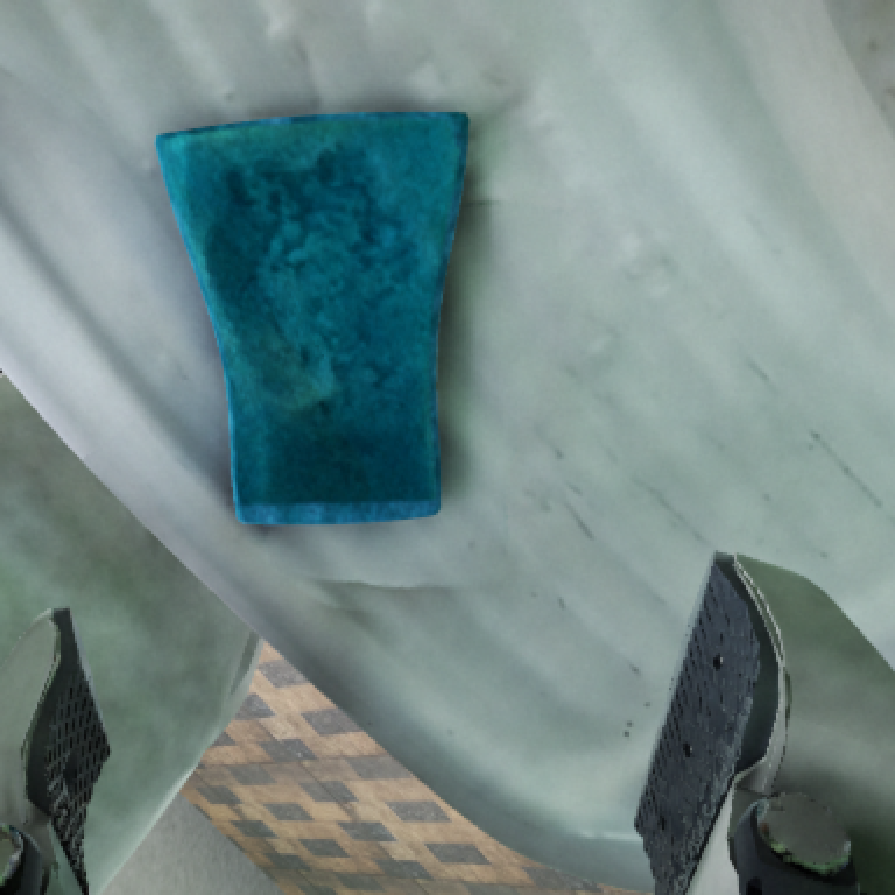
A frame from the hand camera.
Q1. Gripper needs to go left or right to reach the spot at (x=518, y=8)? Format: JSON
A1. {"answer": "right"}

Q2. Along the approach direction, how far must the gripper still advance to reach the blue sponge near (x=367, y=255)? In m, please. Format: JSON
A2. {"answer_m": 0.100}

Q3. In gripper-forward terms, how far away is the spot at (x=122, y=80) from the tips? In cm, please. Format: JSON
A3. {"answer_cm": 12.6}

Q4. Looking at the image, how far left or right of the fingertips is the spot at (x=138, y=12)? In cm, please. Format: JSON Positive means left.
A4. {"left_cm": 6.3}

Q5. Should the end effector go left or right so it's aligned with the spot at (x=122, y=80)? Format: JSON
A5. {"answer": "left"}

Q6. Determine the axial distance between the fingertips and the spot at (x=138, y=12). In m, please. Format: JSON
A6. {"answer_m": 0.130}

